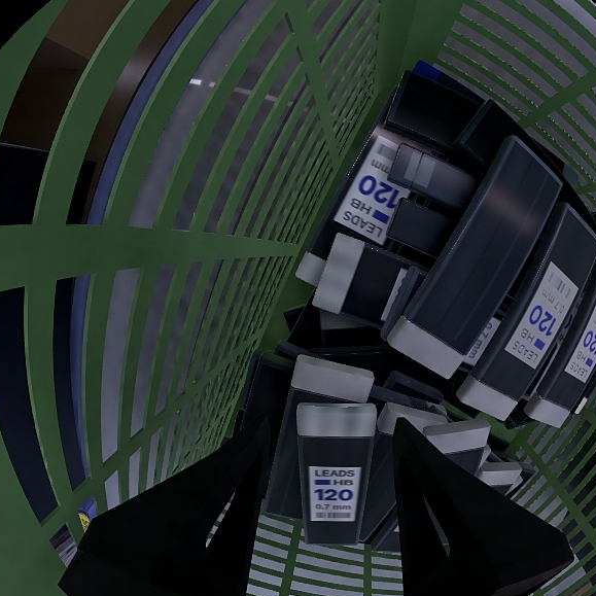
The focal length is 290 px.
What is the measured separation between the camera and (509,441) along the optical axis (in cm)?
17.3

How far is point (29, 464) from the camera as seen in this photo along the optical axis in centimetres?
12.0

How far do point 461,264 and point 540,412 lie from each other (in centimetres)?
9.2

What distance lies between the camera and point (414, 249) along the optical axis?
0.120m

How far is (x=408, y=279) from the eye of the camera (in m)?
0.108

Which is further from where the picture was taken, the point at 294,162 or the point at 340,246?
the point at 294,162

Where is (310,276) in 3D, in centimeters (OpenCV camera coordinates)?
(0.5, -0.9, 12.7)

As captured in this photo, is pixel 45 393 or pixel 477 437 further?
pixel 477 437

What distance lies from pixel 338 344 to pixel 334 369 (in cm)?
3.8

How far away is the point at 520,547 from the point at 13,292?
0.207 m

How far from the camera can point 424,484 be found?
0.200 ft

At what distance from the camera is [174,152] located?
0.163m

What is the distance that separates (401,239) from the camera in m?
0.112

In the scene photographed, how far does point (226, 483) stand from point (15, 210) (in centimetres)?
14.9

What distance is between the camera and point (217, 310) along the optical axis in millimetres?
181

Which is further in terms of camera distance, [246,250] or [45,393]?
[246,250]

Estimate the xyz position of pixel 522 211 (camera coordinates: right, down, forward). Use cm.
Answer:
(8.5, -3.6, 8.7)
